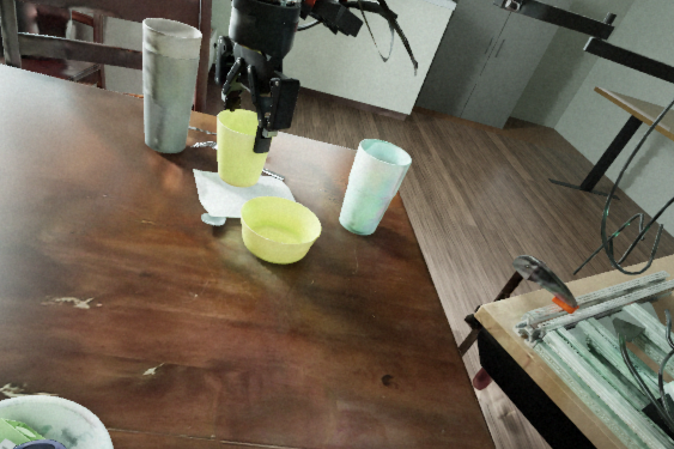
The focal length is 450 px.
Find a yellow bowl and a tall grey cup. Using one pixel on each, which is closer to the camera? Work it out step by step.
Yellow bowl: pixel (275, 238), depth ~ 69.0 cm
Tall grey cup: pixel (171, 131), depth ~ 77.7 cm
Depths: 69.0 < 77.7
Closer: yellow bowl
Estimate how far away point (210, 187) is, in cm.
74.2
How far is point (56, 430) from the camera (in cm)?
37.8
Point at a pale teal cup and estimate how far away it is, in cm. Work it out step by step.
Pixel: (381, 180)
Opposite edges: (348, 230), (390, 143)
Size in pixels = sqrt((390 - 348)**2 + (230 - 143)**2) = 97 px
True size ~ 15.8 cm
Depth = focal length * true size / size in pixels = 450 * 15.8 / 97 = 73.3 cm
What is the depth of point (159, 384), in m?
0.45
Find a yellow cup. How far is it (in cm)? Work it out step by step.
Pixel: (230, 145)
Opposite edges: (243, 110), (243, 187)
Size in pixels = 187 - 110 = 77 px
True size ~ 10.6 cm
Depth = focal length * true size / size in pixels = 450 * 10.6 / 77 = 61.9 cm
